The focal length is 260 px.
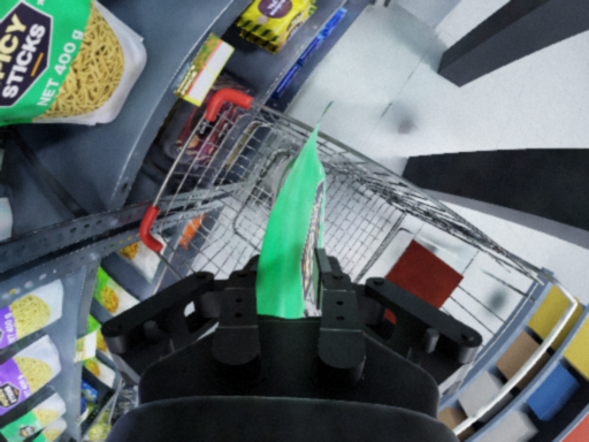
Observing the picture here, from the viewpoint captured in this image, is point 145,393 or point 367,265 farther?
point 367,265

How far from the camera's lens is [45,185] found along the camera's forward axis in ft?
0.940

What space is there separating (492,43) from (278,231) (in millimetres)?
1050

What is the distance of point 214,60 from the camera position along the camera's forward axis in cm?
29.8

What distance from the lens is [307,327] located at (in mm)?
80

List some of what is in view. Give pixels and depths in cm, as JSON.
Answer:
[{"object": "wire shopping cart", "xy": [422, 269], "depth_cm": 52.2}, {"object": "green snack packet", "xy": [304, 174], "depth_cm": 13.4}, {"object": "purple pouch", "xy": [37, 357], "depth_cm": 29.8}]

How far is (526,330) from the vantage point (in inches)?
43.99

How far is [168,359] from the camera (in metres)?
0.060

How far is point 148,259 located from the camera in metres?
0.661

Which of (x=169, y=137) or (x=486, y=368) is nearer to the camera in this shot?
(x=169, y=137)

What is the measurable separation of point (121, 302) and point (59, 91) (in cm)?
78.0

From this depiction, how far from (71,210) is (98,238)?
0.070m

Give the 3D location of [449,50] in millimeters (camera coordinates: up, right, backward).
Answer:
(819, 742, -888)

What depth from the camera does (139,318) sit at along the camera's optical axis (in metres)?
0.075

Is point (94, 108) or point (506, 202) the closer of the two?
point (94, 108)

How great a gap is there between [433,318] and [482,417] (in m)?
1.991

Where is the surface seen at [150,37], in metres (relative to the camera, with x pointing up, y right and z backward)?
(0.248, -0.195, -0.247)

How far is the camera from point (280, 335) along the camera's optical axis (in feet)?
0.248
